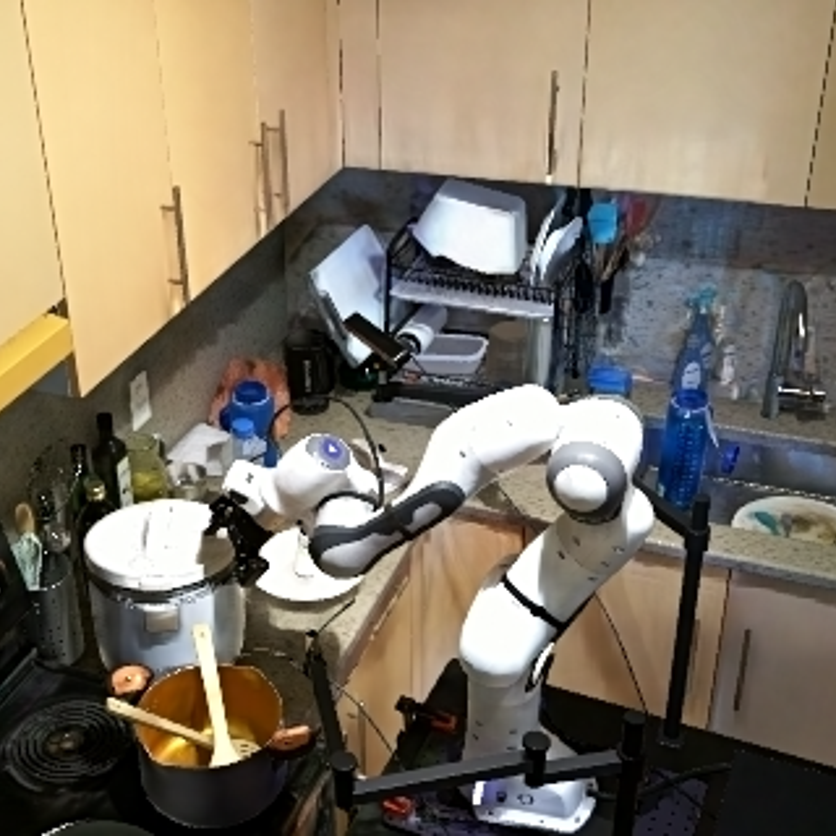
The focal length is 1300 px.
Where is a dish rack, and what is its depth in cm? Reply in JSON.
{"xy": [474, 291], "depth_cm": 297.0}
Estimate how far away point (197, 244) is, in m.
2.243
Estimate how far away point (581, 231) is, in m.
2.964
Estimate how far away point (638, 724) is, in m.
1.566
